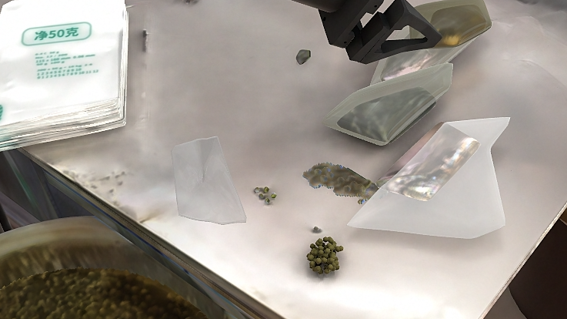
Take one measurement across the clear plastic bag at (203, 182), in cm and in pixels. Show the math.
True size ≈ 5.0 cm
Edges: (175, 187), (232, 179)
Apparent size = sqrt((232 - 175)^2 + (187 - 179)^2) = 58 px
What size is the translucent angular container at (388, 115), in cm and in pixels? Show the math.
True size ≈ 11.2 cm
Edges: (335, 129), (446, 92)
Apparent size = sqrt((446 - 335)^2 + (129 - 92)^2) = 117 px
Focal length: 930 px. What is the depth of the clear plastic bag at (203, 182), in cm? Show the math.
Distance from the camera = focal length * true size / apparent size = 930 * 5.0 / 58 = 80.2 cm
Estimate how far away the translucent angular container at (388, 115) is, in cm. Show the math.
Distance from the camera = focal length * true size / apparent size = 930 * 11.2 / 117 = 89.0 cm
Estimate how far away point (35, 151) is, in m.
0.86
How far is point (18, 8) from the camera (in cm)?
91.9
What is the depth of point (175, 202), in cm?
81.9
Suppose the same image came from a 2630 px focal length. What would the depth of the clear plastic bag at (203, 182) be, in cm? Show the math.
Distance from the camera = focal length * true size / apparent size = 2630 * 5.0 / 58 = 226.7 cm
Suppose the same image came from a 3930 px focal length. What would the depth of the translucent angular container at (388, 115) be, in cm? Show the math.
Distance from the camera = focal length * true size / apparent size = 3930 * 11.2 / 117 = 376.2 cm
